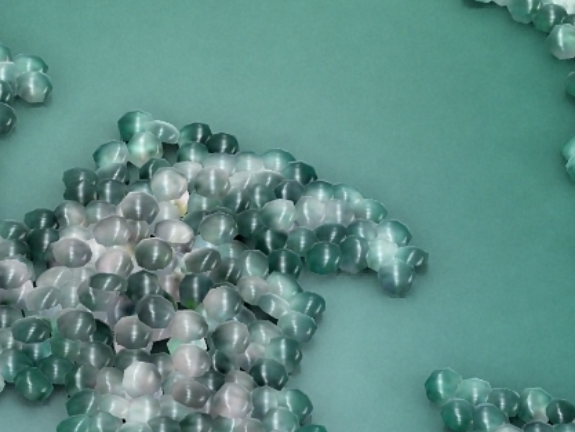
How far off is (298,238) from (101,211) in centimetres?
2.1

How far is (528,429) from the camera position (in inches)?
14.56

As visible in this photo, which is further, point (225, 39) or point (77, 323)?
point (225, 39)

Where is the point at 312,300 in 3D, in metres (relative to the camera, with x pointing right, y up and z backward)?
(0.003, -0.009, -0.380)

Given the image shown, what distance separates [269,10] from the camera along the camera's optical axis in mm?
413

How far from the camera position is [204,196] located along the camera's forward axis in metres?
0.389

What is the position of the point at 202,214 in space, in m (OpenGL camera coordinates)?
(-0.009, 0.000, -0.387)

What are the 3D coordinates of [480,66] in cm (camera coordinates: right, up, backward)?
(2.2, 1.7, -40.9)

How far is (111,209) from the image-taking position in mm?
387

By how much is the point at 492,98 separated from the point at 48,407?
0.221ft

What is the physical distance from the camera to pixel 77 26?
40.9 centimetres

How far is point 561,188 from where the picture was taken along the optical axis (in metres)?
0.397

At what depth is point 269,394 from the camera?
0.371m

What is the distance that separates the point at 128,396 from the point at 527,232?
0.165 ft

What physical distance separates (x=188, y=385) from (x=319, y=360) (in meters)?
0.016

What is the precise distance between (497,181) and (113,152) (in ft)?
0.138

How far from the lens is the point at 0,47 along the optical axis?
1.320 ft

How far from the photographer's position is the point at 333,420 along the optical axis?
14.65 inches

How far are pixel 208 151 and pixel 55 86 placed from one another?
0.020 metres
